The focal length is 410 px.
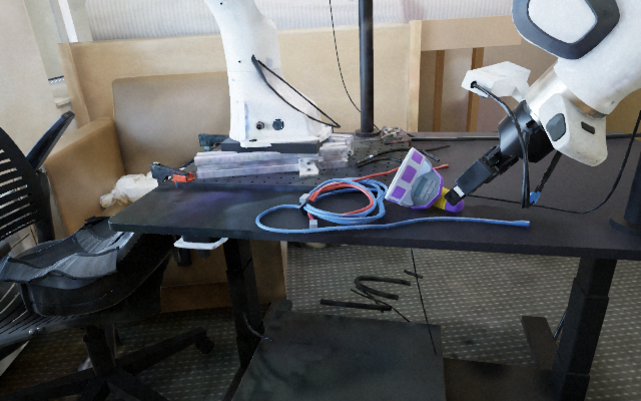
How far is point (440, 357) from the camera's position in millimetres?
1042

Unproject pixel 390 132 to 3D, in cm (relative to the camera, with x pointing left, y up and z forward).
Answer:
(-17.6, 17.1, 104.6)

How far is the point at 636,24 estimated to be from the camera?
415 mm

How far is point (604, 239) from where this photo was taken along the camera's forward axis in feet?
1.842

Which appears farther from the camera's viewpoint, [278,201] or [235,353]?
[235,353]

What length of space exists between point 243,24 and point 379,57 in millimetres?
1239

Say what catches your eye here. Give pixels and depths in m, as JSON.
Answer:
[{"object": "toy", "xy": [427, 185], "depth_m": 0.669}]

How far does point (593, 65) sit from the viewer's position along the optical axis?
0.451 meters

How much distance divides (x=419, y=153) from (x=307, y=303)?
105.7cm

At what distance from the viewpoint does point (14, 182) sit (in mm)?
1079

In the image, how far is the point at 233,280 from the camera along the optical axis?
1051mm

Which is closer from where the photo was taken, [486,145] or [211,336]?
[486,145]

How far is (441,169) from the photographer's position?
0.844 m

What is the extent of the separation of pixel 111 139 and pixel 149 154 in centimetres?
15.3

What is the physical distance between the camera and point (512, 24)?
73.43 inches

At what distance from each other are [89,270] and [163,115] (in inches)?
42.06

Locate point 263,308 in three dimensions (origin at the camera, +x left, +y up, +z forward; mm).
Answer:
(212, -403, 1549)

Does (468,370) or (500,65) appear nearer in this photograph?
(500,65)
